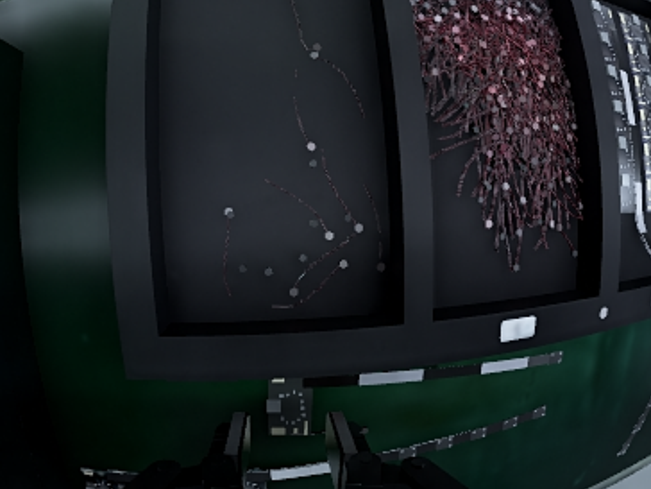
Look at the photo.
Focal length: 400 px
Along the optical axis, the point at (394, 448) is offset behind the point at (6, 303) by 5.3 centimeters.
The real-world distance between the circuit board near (292, 403) and the black parts tray near (322, 153) is approximately 12.3 centimeters.
The black parts tray near (322, 153) appears at a camera distance of 17.5 centimeters.
The z-distance from the camera to the point at (102, 117) is 16.8 centimeters.
